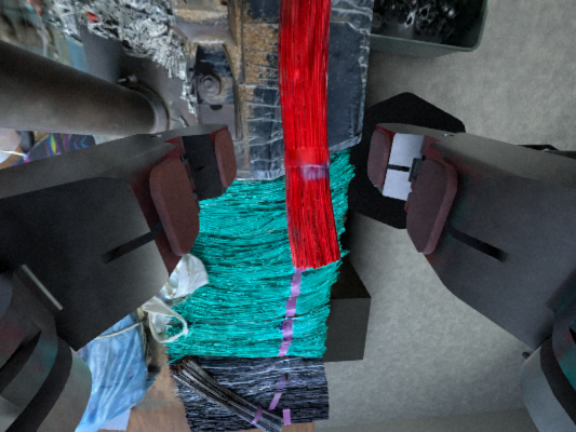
[INFO] which farther the point at x=428, y=197 vs the point at x=387, y=261: point at x=387, y=261
[INFO] camera depth of the point at x=238, y=379 (centimeters): 38.6
[INFO] sensor-to-point at x=185, y=138 distance (centimeters): 10.1
[INFO] the point at x=382, y=262 camera range (centimeters): 133.6
[INFO] depth at the point at x=131, y=237 (centimeters): 5.5
